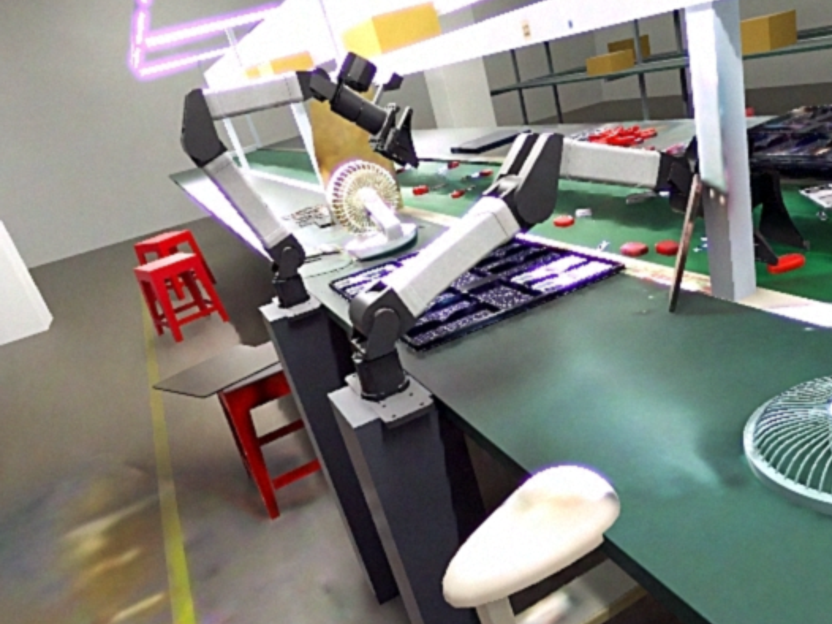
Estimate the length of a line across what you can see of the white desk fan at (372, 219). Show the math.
True span ≈ 24.4 cm
Edge pixels: (346, 163), (389, 256)
Apparent span = sqrt((389 - 346)^2 + (256 - 163)^2) = 102 px
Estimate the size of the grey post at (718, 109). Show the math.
True span ≈ 38.0 cm
Edge pixels: (711, 1), (732, 300)
Apparent span = sqrt((732 - 711)^2 + (300 - 1)^2) = 300 px
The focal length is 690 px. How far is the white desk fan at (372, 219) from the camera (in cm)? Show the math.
Depth = focal length * true span / apparent span = 690 * 24.4 / 102 = 165.1 cm
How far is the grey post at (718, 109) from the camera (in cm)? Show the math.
Depth = focal length * true span / apparent span = 690 * 38.0 / 300 = 87.4 cm
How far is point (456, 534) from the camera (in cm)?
100.7
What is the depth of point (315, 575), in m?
1.891
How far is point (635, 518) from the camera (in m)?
0.601
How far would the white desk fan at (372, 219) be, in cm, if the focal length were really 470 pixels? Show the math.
Depth = focal length * true span / apparent span = 470 * 24.4 / 102 = 112.4 cm
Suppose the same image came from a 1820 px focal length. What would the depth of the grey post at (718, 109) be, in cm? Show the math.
Depth = focal length * true span / apparent span = 1820 * 38.0 / 300 = 230.5 cm
